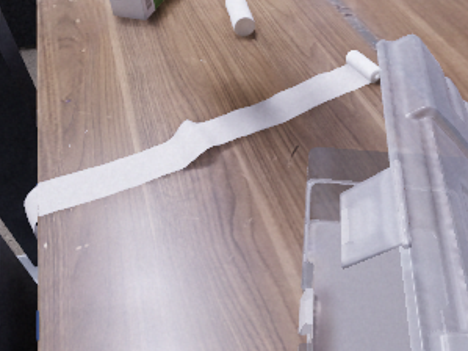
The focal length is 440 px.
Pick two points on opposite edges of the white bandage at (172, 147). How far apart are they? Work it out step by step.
True size ≈ 45.1 cm
Opposite edges: (26, 215), (367, 59)
Size in pixels = √((367 − 26)² + (215 − 59)²) = 375 px
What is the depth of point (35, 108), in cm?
76.9
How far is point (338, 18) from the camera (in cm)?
67.4
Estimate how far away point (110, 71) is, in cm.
58.9
